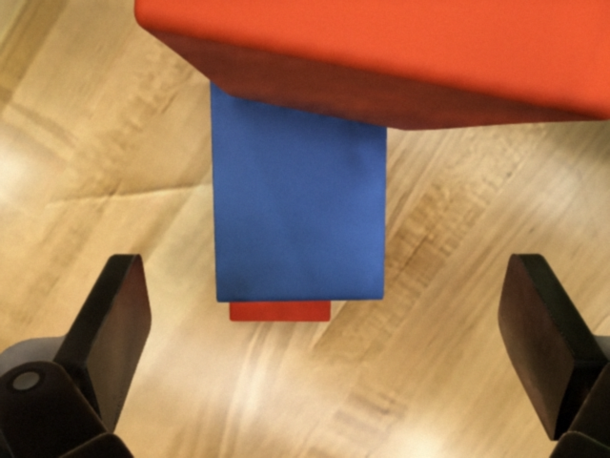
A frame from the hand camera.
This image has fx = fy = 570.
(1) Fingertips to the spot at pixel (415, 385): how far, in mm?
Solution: approximately 127 mm
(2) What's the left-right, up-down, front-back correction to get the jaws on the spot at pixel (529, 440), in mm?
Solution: 96 mm right, 130 mm down and 50 mm forward
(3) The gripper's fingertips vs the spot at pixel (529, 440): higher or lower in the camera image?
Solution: higher
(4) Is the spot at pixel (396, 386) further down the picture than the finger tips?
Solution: yes
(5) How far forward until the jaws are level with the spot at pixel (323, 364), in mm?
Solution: approximately 61 mm
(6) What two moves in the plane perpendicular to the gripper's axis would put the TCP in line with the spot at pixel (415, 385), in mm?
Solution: 43 mm right and 104 mm down
